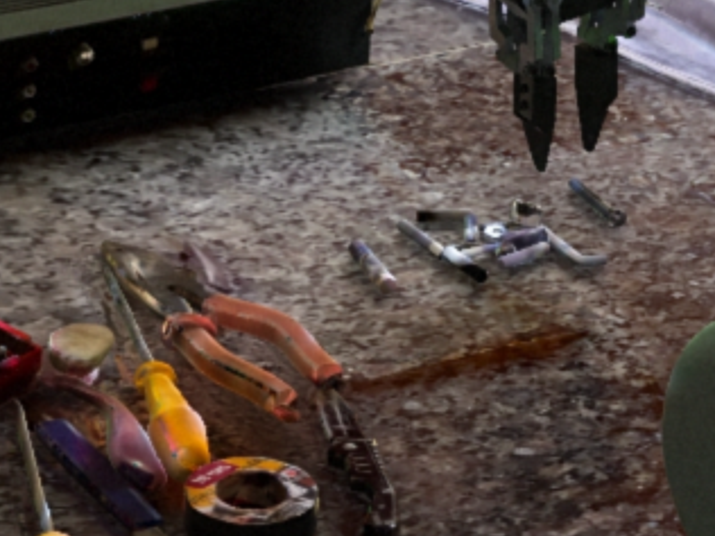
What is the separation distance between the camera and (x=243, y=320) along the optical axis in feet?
9.147

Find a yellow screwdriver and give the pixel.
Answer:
(175, 439)

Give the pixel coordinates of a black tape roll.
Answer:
(202,525)

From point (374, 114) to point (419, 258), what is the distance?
170 millimetres

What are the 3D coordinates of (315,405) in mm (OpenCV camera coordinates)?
(-21, 69, 2754)

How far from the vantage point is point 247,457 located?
8.754 feet

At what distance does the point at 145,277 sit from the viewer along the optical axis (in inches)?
111.75

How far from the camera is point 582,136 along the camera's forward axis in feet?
9.529

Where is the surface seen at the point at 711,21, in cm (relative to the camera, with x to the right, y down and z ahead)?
(20.2, -14.1, 313.6)

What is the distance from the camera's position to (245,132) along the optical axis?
3019mm

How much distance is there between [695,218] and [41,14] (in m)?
0.372

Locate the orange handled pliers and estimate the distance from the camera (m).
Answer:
(145, 279), 2.836 m

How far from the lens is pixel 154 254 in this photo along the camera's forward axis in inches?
112.81

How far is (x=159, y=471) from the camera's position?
2673mm

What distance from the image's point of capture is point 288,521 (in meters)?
2.618
